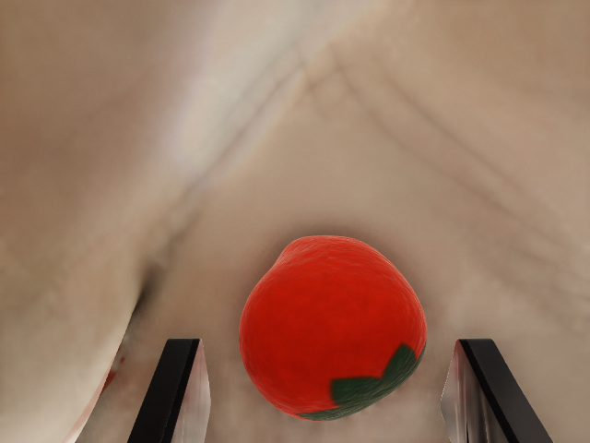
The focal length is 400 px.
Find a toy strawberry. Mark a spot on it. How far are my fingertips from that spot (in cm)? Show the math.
Where the fingertips would meet: pixel (327, 358), depth ~ 9.0 cm
Toy strawberry: pixel (346, 320), depth ~ 7.0 cm
Forward = object depth - fingertip depth = 7.0 - 9.0 = -2.0 cm
Right of the fingertips ~ 0.2 cm
Down from the fingertips ~ -1.3 cm
Straight-line distance = sqrt(forward**2 + right**2 + down**2) = sqrt((-2.0)**2 + 0.2**2 + (-1.3)**2) = 2.4 cm
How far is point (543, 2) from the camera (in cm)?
6.7
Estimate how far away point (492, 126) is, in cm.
9.5
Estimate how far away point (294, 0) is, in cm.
7.9
